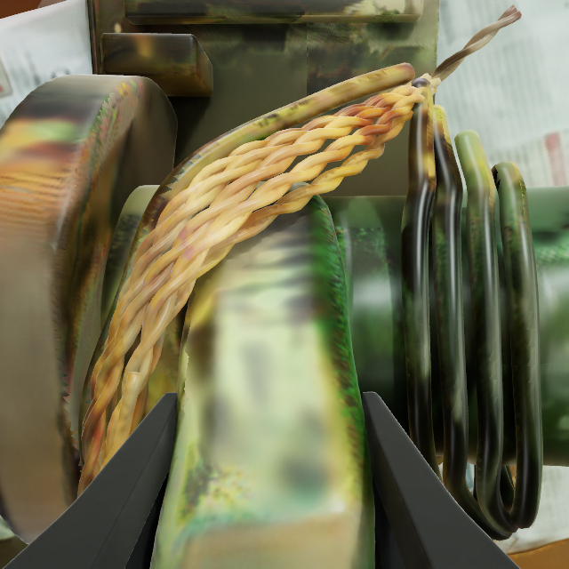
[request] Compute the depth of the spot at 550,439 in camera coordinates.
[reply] around 5.5 inches
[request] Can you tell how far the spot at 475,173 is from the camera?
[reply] around 5.5 inches
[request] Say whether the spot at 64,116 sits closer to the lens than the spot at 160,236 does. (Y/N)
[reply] N
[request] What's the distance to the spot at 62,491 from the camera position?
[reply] around 5.3 inches
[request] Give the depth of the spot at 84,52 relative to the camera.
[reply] around 9.5 inches
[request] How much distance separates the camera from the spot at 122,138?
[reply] around 6.4 inches
